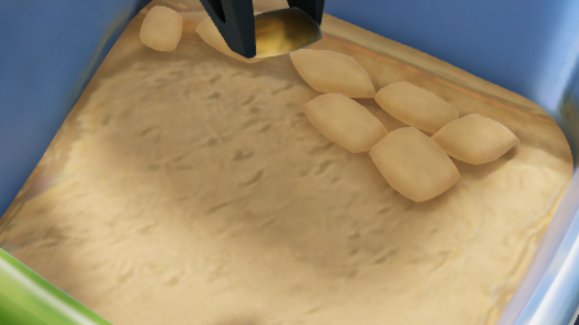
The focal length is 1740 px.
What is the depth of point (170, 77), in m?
0.791
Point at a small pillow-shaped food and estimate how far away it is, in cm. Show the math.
Pixel: (277, 41)
Endpoints: (282, 9), (289, 52)
Span in the image = √((289 − 282)² + (52 − 9)²) = 44 px
Physical span ≈ 1.7 cm
Distance = focal length × physical span ÷ span in the image = 1740 × 1.7 ÷ 44 = 67.2 cm
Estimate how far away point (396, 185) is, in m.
0.741
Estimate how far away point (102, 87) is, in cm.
79.3
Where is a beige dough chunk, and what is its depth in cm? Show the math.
Pixel: (413, 102)
Endpoints: (408, 124), (425, 90)
Span in the image = √((425 − 408)² + (124 − 90)²) = 38 px
Physical span ≈ 1.7 cm
Distance = focal length × physical span ÷ span in the image = 1740 × 1.7 ÷ 38 = 77.8 cm
